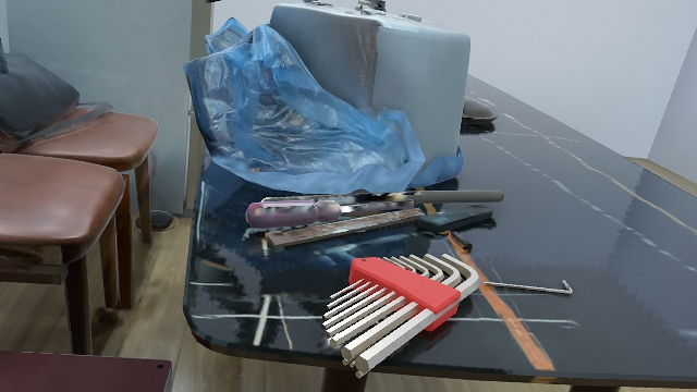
In this picture, how far from the camera is the brown chair at [59, 231]? Round it. Write numbers in words. Answer: One hundred seven centimetres.
How much farther away does the dark grey bag at [40, 96] sit than the purple handled screwdriver at [277, 213]? Round it. Write numbers in words. Answer: One hundred thirteen centimetres.
Does the camera see the surface at [113, 113] from a shorter distance than the surface at [68, 282]? Write 1 for yes and 0 for no. Answer: 0
